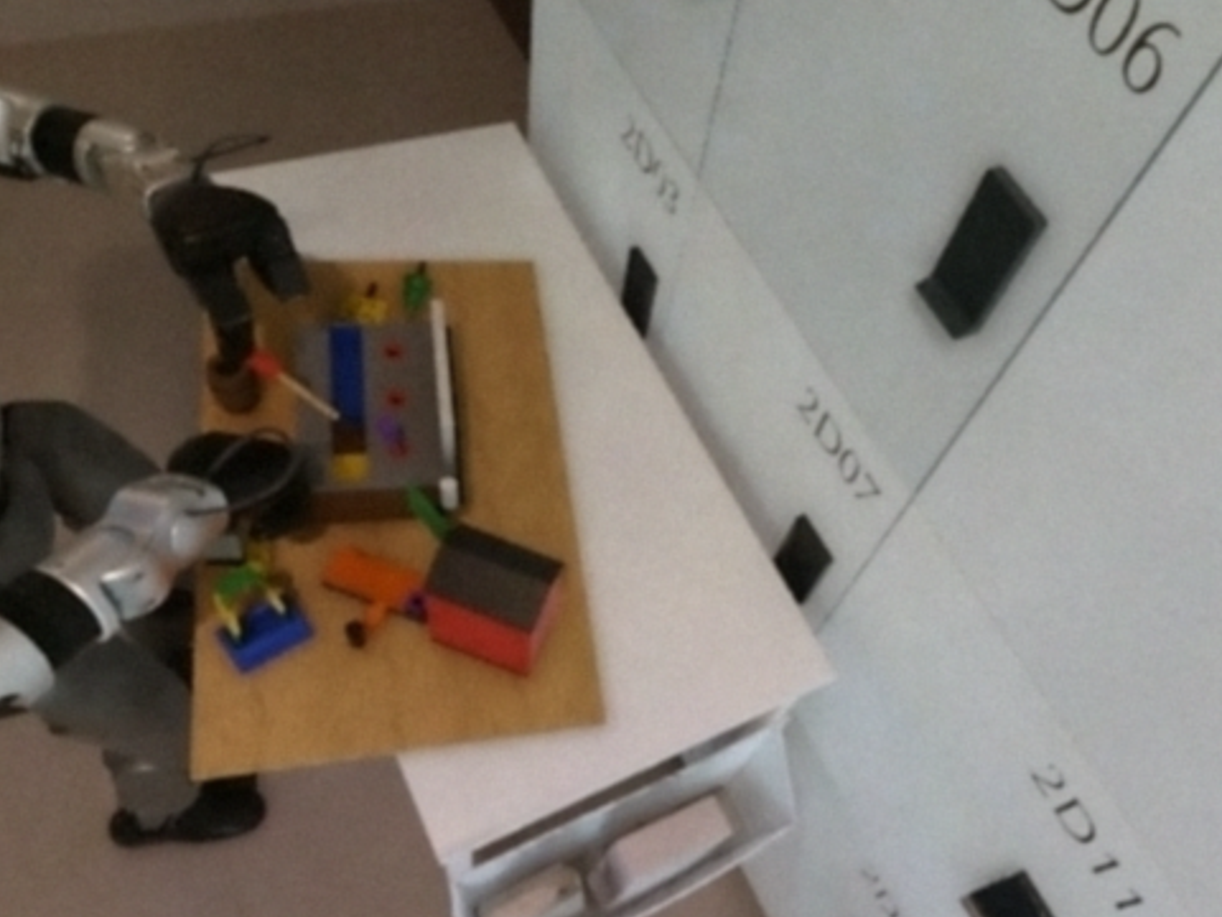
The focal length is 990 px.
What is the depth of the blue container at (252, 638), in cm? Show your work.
Actual span ≈ 6.8 cm
Opposite edges: (227, 653), (299, 613)
Span in the image = √((299 - 227)² + (653 - 613)²) = 82 px
Distance from the camera = focal length × actual span / span in the image = 990 × 6.8 / 82 = 82.1 cm
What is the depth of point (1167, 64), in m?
0.49
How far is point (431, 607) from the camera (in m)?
0.82
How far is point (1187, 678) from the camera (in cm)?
62.1
